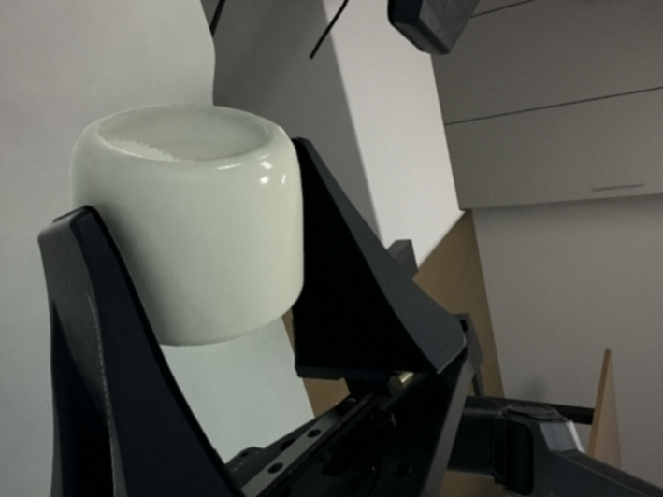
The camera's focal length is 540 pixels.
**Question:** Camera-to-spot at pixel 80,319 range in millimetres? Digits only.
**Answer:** 105

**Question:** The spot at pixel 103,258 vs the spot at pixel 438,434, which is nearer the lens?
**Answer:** spot at pixel 103,258

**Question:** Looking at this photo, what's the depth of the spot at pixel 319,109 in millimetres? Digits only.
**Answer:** 1143

